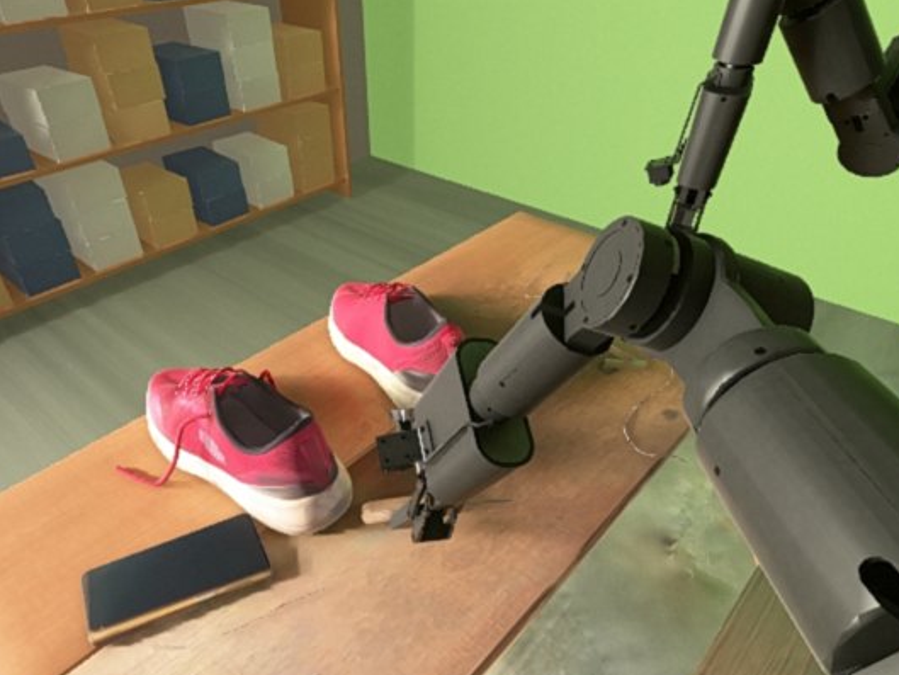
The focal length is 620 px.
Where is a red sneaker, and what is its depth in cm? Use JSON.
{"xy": [262, 485], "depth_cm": 58.8}
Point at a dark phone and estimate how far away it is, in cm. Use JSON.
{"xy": [226, 553], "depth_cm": 57.9}
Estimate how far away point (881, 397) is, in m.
0.198
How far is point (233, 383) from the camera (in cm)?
61.3
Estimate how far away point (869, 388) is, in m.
0.202
